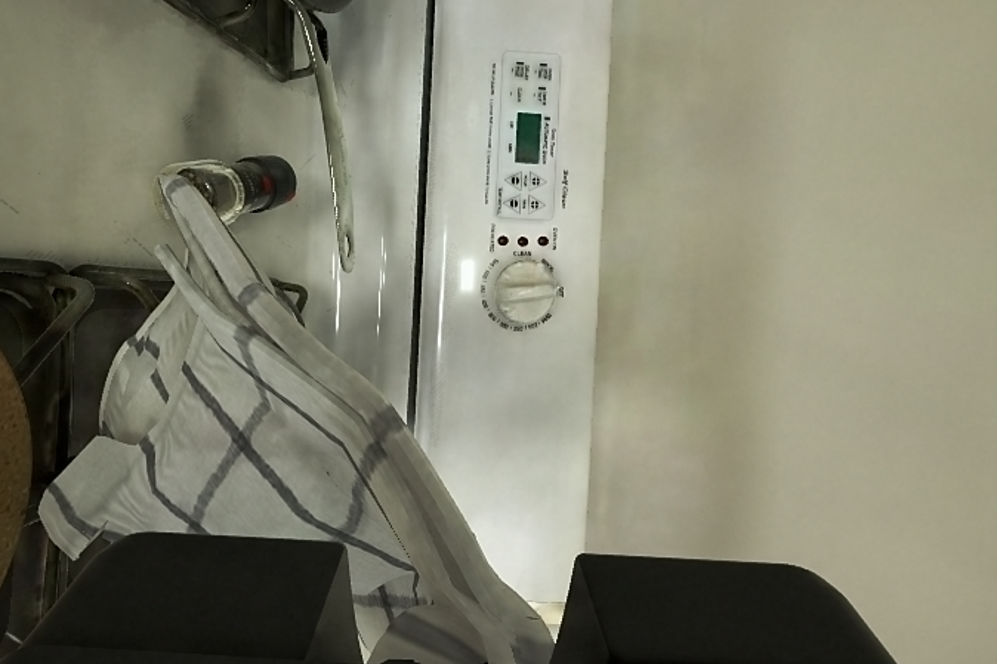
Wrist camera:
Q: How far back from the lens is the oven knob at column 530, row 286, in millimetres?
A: around 482 mm
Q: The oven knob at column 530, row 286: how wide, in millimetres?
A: around 59 mm
